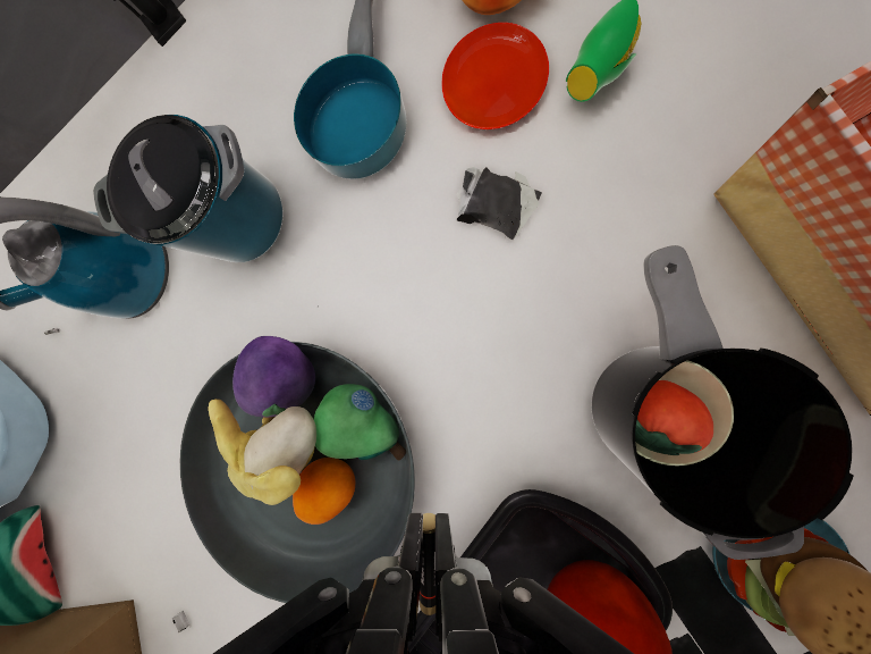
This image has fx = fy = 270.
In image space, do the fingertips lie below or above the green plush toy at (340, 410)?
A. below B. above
A.
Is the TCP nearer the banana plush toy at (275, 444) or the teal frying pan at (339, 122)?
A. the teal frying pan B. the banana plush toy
B.
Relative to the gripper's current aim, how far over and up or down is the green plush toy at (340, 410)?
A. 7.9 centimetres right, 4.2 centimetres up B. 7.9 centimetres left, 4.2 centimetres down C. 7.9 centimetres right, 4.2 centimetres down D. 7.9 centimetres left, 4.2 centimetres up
D.
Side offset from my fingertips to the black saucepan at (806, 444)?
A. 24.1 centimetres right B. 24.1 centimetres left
A.
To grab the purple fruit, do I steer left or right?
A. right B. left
B.
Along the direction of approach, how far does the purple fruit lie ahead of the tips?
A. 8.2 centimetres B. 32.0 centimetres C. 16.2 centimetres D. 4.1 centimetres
A.
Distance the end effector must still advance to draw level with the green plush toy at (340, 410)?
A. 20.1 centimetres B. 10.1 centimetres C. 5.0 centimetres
B.
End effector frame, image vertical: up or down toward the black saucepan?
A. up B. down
A.
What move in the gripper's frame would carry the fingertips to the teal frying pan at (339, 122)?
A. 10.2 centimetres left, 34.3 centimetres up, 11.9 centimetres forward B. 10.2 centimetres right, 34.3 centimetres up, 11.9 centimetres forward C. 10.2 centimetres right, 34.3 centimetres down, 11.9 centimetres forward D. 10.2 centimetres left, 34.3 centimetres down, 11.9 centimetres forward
A.
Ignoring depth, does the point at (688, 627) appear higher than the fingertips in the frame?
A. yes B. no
B.
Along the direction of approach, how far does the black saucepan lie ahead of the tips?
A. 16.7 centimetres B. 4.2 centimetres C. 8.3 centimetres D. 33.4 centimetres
B.
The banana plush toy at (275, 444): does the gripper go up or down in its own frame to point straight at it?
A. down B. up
B.
